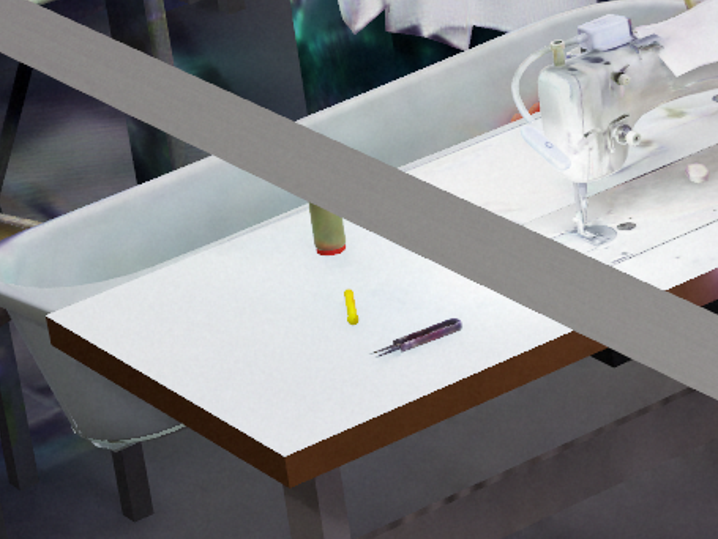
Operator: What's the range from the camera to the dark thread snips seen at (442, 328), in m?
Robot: 4.17 metres, roughly.
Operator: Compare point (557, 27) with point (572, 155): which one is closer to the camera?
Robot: Pretty sure it's point (572, 155).
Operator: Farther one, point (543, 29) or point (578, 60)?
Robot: Point (543, 29) is more distant.
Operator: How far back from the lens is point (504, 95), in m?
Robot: The camera is 5.05 metres from point (504, 95).
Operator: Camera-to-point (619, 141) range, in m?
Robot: Looks like 4.27 metres.
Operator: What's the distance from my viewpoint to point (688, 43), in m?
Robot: Roughly 4.31 metres from the viewpoint.
